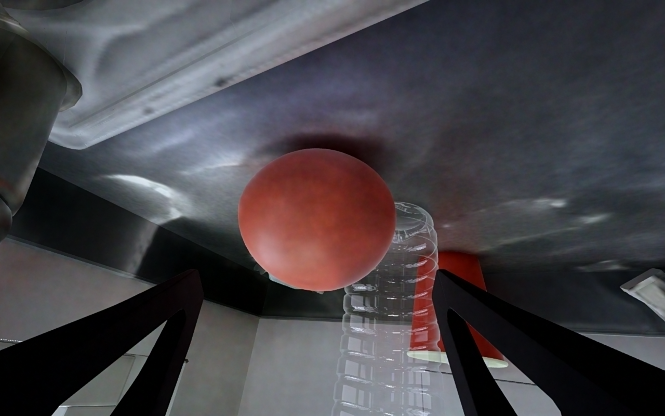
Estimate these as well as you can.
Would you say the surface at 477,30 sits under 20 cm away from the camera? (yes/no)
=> yes
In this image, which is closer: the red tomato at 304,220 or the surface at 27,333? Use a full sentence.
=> Of the surface at 27,333 and the red tomato at 304,220, the one nearer the lens is the red tomato at 304,220.
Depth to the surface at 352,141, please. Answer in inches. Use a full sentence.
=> The surface at 352,141 appears at a camera distance of 6.1 in.
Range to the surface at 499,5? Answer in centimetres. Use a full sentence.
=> The estimated depth of the surface at 499,5 from the camera is 9.2 cm.
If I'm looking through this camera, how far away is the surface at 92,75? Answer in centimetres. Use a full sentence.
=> In this image, the depth of the surface at 92,75 is roughly 13.3 cm.
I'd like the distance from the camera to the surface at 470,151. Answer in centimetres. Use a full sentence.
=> The surface at 470,151 lies at roughly 15.0 cm from the camera.
